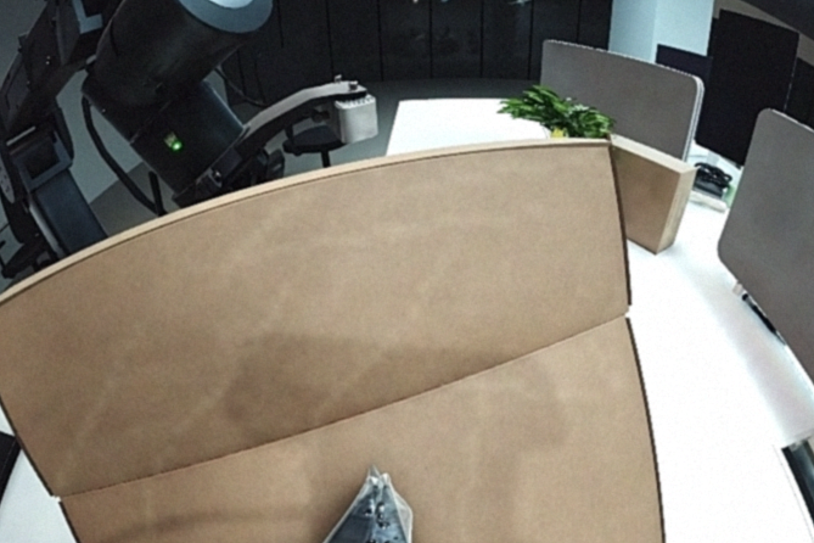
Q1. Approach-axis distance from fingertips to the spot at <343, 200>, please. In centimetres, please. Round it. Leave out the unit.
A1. 2

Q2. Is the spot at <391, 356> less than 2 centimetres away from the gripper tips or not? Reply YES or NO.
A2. NO

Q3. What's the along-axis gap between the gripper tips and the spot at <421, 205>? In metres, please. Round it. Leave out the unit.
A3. 0.03

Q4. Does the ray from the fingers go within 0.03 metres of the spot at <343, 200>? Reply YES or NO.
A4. NO

